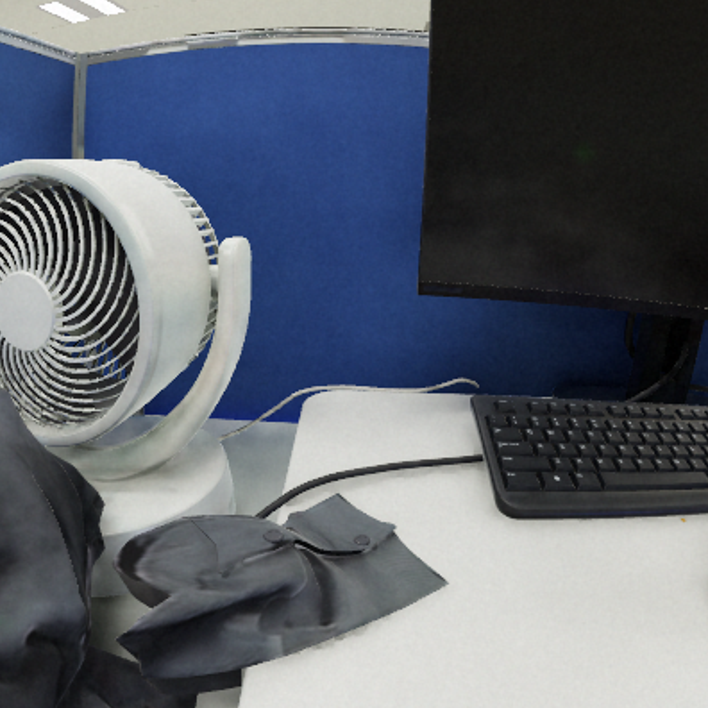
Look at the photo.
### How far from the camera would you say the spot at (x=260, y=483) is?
Roughly 47.4 cm from the viewpoint.

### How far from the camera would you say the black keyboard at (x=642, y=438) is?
Roughly 39.8 cm from the viewpoint.

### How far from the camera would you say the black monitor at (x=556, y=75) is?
Roughly 34.0 cm from the viewpoint.

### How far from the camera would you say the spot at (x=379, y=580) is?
Roughly 27.4 cm from the viewpoint.

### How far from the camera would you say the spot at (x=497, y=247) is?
Roughly 39.0 cm from the viewpoint.

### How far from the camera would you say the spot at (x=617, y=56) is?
Roughly 33.0 cm from the viewpoint.

